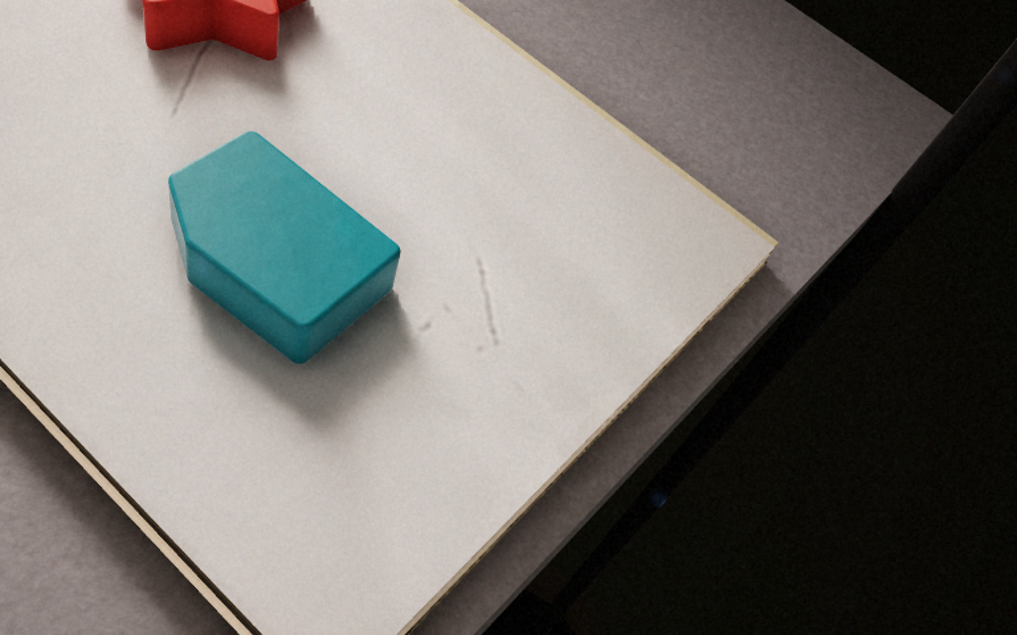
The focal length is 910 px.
Measured side to side, is the teal block at (299,295) larger than 0.07 m?
a: Yes
b: No
Answer:
b
Actual length of the teal block at (299,295), please.
a: 0.044 m
b: 0.062 m
c: 0.089 m
d: 0.031 m
Answer:
b
How far back from the lens is the teal block at (299,295)?
a: 0.804 m
b: 0.430 m
c: 0.230 m
d: 1.504 m
Answer:
c
